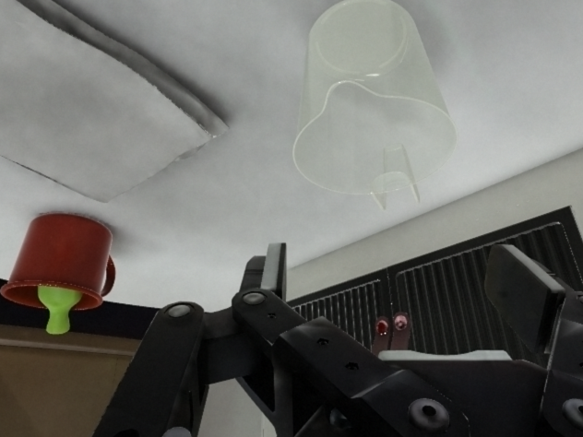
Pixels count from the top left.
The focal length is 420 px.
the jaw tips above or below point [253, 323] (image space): Above.
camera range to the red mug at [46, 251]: 41 centimeters.
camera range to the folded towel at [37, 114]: 28 centimeters.
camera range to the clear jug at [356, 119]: 27 centimeters.
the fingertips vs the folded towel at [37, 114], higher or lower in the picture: Lower.
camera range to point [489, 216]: 40 centimeters.
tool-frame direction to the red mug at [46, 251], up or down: Down.
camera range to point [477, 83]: 29 centimeters.
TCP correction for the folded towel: Left: 21 centimeters / up: 4 centimeters.
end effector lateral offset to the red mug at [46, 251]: Left: 28 centimeters.
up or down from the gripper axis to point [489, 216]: Down.
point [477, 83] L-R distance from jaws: Right: 9 centimeters.
